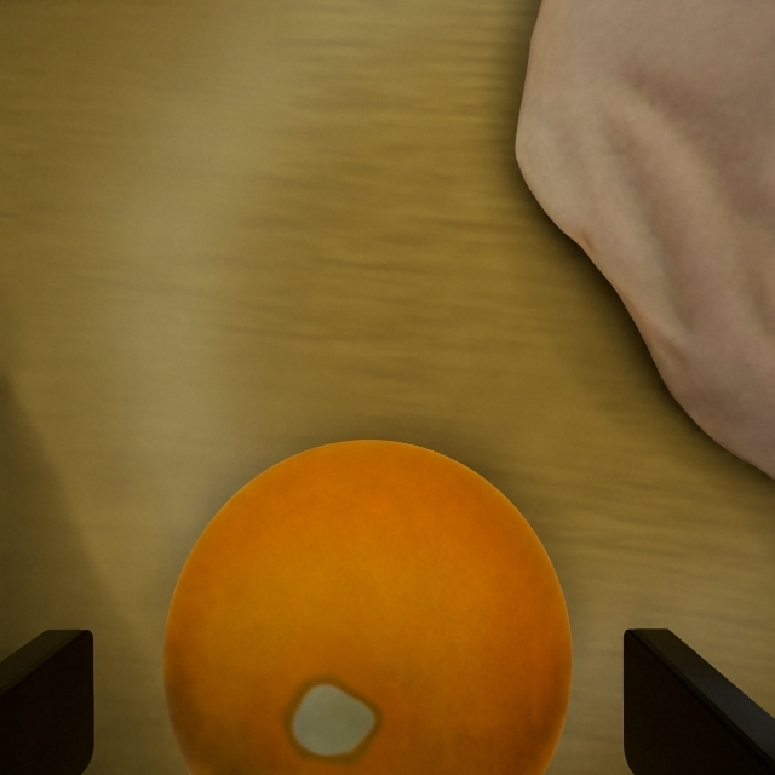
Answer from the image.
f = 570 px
Query: Pixel [5, 451]: still ahead of the fingertips after they advance 14 mm in the direction they face?
A. Yes
B. No
Result: A
Query: how much further does the gripper need to advance to be level with pixel [365, 75]
A. 59 mm
B. 16 mm
C. 31 mm
D. 8 mm
Result: C
Query: pixel [535, 300] less than 69 mm from the end effector fingertips
A. Yes
B. No
Result: B
Query: Estimate the sideways and vertical offset of pixel [5, 451] from the gripper's line of sight.
A. 89 mm right and 34 mm down
B. 89 mm right and 34 mm up
C. 89 mm left and 34 mm down
D. 89 mm left and 34 mm up
Result: D
Query: What's the image-vertical offset of pixel [365, 75] from the gripper's line in the wrist camera?
A. 124 mm down
B. 124 mm up
Result: B
